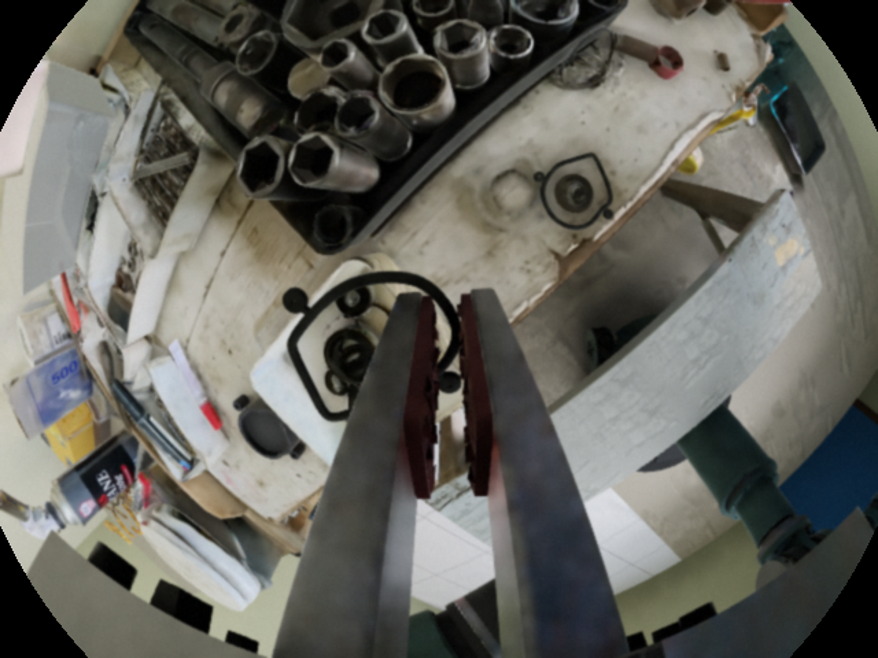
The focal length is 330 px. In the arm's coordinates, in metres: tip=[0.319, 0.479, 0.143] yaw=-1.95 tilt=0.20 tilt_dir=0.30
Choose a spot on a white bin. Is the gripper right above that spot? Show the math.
White bin: pixel (144, 310)
Spot straight below the gripper: (472, 263)
Error right in the picture ≈ -0.271 m
Error up in the picture ≈ -0.012 m
Picture right, in the arm's axes = (cos(yaw), sin(yaw)) = (cos(-1.95), sin(-1.95)) = (-0.370, -0.929)
Picture up, in the arm's axes = (-sin(yaw), cos(yaw)) = (0.929, -0.370)
Move = error right × picture right + error up × picture up = -0.271 × (-0.370, -0.929) + (-0.012) × (0.929, -0.370) = (0.089, 0.256) m
New position = tip + move = (0.319, 0.479) + (0.089, 0.256) = (0.408, 0.735) m
Distance to move = √(0.089² + 0.256²) = 0.271 m
Lined up (within 0.02 m)? 0.271 ≥ 0.02, so no
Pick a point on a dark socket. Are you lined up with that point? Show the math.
Dark socket: pixel (269, 66)
Spot straight below the gripper: (472, 263)
Error right in the picture ≈ -0.095 m
Error up in the picture ≈ 0.122 m
Picture right, in the arm's axes = (cos(yaw), sin(yaw)) = (cos(-1.95), sin(-1.95)) = (-0.370, -0.929)
Picture up, in the arm's axes = (-sin(yaw), cos(yaw)) = (0.929, -0.370)
Move = error right × picture right + error up × picture up = -0.095 × (-0.370, -0.929) + 0.122 × (0.929, -0.370) = (0.148, 0.043) m
New position = tip + move = (0.319, 0.479) + (0.148, 0.043) = (0.467, 0.522) m
Distance to move = √(0.148² + 0.043²) = 0.154 m
Lined up (within 0.02 m)? 0.154 ≥ 0.02, so no
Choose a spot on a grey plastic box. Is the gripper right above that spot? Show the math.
Grey plastic box: pixel (73, 248)
Spot straight below the gripper: (472, 263)
Error right in the picture ≈ -0.365 m
Error up in the picture ≈ 0.062 m
Picture right, in the arm's axes = (cos(yaw), sin(yaw)) = (cos(-1.95), sin(-1.95)) = (-0.370, -0.929)
Picture up, in the arm's axes = (-sin(yaw), cos(yaw)) = (0.929, -0.370)
Move = error right × picture right + error up × picture up = -0.365 × (-0.370, -0.929) + 0.062 × (0.929, -0.370) = (0.193, 0.316) m
New position = tip + move = (0.319, 0.479) + (0.193, 0.316) = (0.512, 0.795) m
Distance to move = √(0.193² + 0.316²) = 0.370 m
Lined up (within 0.02 m)? 0.370 ≥ 0.02, so no
